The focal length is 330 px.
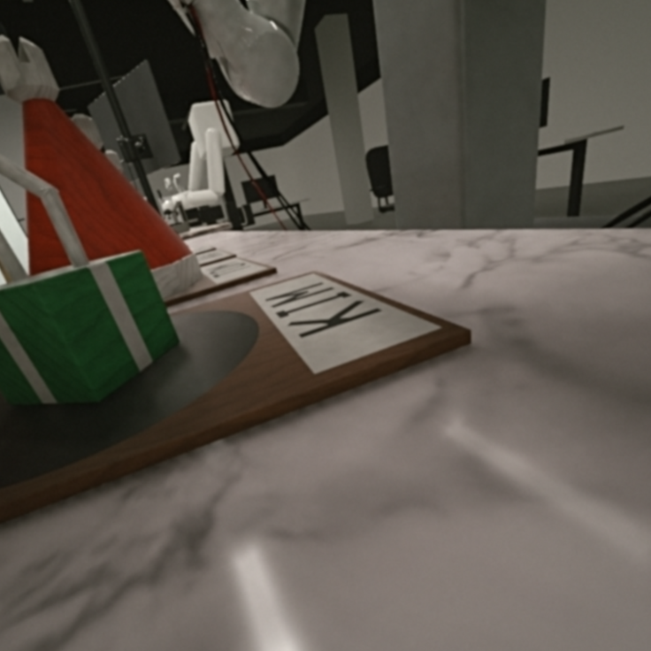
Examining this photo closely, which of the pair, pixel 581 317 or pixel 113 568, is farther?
pixel 581 317

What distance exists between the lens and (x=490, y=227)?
380 millimetres

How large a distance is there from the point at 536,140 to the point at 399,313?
387 millimetres

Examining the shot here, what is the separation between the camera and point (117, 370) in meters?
0.091

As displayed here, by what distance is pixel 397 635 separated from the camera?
1.28 inches

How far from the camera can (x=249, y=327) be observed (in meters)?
0.119

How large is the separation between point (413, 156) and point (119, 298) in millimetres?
386

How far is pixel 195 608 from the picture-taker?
38mm

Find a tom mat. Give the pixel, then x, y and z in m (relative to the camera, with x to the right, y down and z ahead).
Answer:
(220, 273), at (-0.080, -0.036, 0.248)

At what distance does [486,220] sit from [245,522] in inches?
15.72

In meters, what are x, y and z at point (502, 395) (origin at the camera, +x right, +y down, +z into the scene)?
(0.034, 0.014, 0.065)

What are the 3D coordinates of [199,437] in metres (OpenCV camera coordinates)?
(-0.026, 0.024, 0.065)

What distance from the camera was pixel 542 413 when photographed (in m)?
0.059

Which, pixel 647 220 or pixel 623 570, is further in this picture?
pixel 647 220

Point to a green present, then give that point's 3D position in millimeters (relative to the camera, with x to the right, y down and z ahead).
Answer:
(15, 341), at (-82, 5, 82)

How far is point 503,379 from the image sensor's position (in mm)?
70

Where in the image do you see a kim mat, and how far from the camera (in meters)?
(294, 359), 0.087 meters

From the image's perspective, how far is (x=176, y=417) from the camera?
7.2cm

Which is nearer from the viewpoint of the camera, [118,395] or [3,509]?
[3,509]

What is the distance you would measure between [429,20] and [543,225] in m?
0.408
